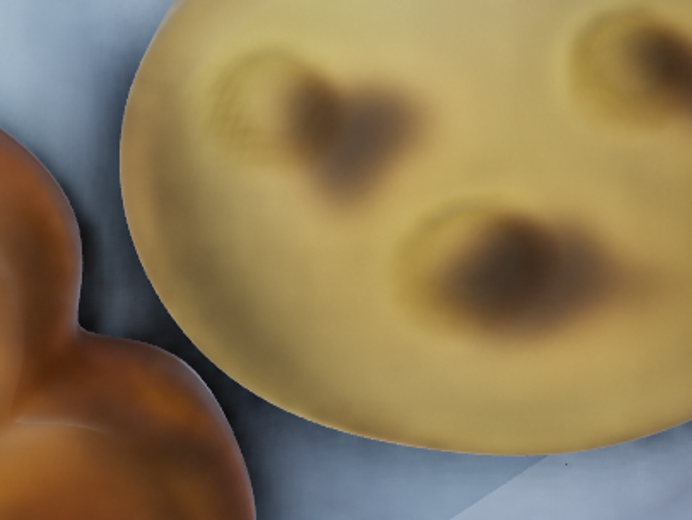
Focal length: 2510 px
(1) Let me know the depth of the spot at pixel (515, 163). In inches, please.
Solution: 5.9
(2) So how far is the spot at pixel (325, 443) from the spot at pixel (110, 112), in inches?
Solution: 1.1
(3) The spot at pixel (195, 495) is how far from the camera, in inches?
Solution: 6.3
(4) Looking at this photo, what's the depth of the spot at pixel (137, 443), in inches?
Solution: 6.2
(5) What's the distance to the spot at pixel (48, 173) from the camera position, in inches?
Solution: 6.2
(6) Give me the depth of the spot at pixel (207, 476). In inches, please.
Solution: 6.3
